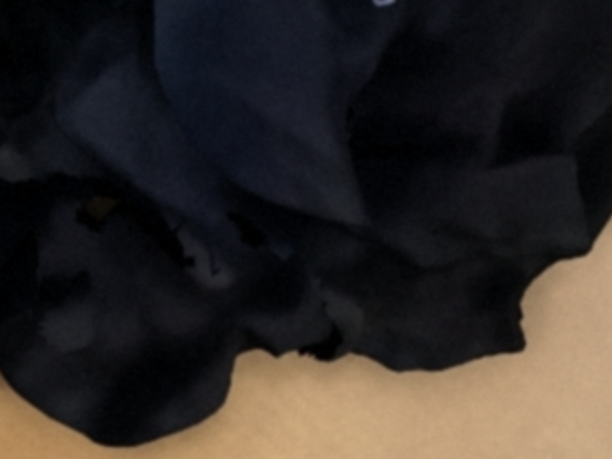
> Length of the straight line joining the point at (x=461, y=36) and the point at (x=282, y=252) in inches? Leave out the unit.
2.9
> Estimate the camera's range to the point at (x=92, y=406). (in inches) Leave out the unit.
15.2
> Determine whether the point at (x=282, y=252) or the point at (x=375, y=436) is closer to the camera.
point at (x=282, y=252)
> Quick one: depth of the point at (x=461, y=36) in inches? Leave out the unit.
13.0
